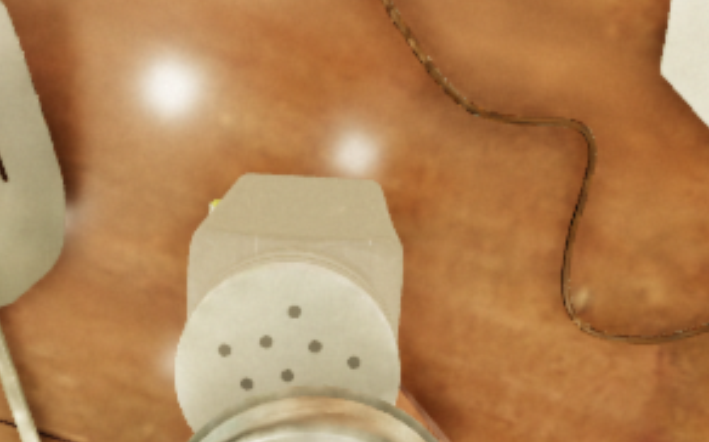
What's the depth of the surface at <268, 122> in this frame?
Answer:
9.2in.
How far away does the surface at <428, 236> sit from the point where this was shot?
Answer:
9.5in.
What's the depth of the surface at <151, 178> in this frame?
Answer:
9.2in.
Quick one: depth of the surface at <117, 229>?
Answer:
9.3in.
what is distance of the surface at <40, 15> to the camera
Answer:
8.9in.
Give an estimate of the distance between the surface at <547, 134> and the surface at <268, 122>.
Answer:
3.2in.
